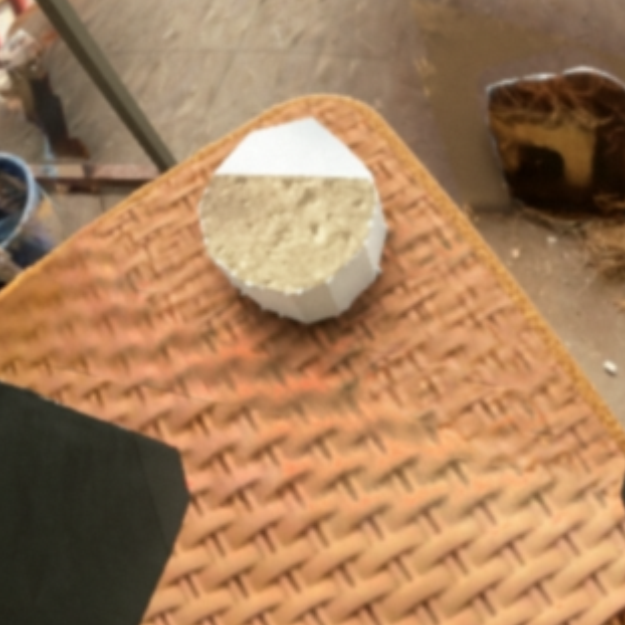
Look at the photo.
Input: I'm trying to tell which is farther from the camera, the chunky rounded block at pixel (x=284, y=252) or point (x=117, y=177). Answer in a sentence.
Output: Point (x=117, y=177) is more distant.
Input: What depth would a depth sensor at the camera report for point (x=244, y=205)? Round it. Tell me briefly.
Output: Depth: 22cm.
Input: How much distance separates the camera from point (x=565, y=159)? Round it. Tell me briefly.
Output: Around 77cm.
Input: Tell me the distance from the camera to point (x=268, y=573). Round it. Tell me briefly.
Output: 20cm or so.
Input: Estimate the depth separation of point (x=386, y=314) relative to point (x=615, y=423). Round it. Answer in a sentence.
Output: My estimate is 3cm.
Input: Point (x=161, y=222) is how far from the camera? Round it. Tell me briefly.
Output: 26cm, roughly.
